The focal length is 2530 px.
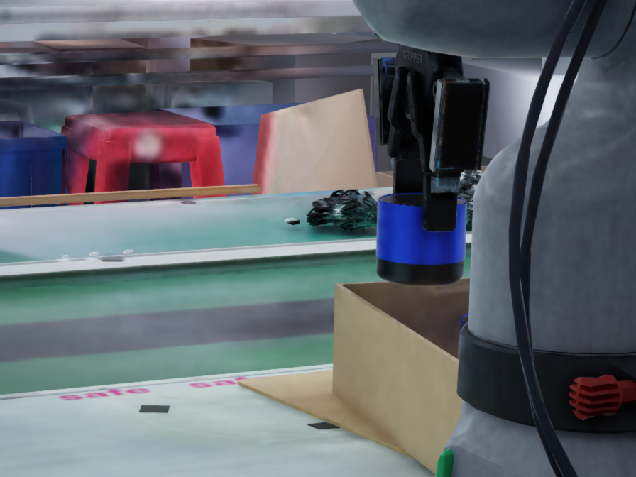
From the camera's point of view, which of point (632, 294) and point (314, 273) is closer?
point (632, 294)

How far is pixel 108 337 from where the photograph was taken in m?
1.985

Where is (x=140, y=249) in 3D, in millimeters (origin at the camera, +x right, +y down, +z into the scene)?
(-163, 10, 2316)

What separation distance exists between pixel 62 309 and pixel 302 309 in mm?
199

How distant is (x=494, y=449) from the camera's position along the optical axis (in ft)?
4.068

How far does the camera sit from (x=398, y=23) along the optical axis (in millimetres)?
1189

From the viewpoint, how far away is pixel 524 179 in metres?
1.137

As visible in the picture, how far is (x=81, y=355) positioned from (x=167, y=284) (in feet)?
0.937

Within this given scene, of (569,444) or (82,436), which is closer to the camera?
(569,444)

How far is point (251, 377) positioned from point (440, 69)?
1.006ft

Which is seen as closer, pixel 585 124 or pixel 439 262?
pixel 585 124

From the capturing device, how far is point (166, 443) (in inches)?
63.81

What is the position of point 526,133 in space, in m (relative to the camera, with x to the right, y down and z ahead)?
(0.094, -0.047, 1.140)

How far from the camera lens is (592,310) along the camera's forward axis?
1218mm

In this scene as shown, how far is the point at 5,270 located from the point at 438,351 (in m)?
0.733

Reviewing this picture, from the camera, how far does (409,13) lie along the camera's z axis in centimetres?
118.0

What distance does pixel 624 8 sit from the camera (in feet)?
3.935

